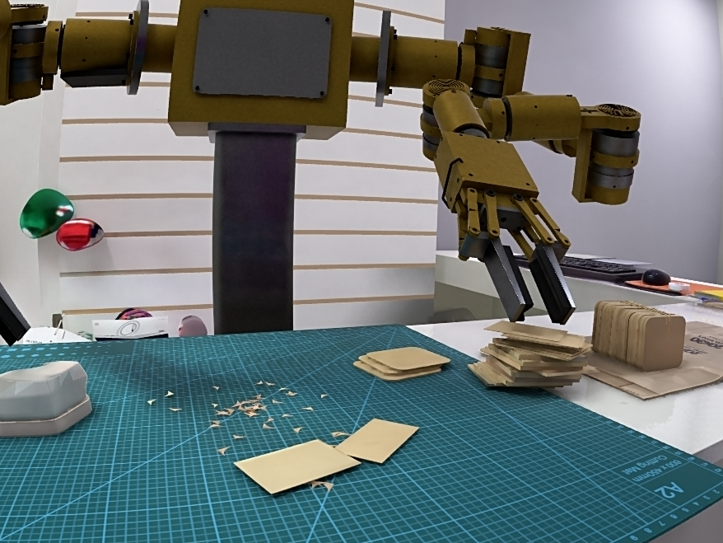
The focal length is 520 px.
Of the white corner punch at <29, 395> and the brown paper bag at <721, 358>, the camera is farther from the brown paper bag.
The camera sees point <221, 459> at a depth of 265mm.
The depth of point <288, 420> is 324mm.
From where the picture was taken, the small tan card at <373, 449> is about 279mm away.
